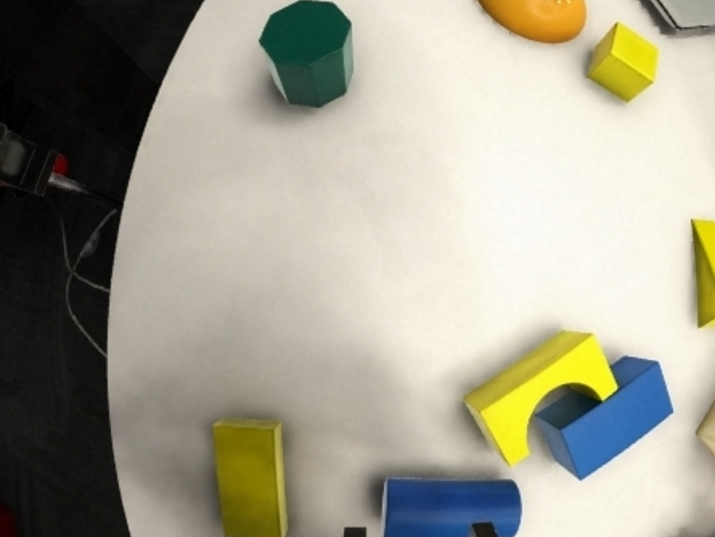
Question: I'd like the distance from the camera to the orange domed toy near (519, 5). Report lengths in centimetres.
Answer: ~18.2 cm

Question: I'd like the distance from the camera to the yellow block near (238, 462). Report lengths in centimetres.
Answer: ~16.4 cm

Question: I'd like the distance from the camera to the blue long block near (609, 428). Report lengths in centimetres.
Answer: ~14.5 cm

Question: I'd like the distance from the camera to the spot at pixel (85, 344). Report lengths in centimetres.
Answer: ~88.8 cm

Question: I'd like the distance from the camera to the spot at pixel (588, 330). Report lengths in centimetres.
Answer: ~18.0 cm

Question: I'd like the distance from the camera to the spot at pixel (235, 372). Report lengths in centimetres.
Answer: ~18.3 cm

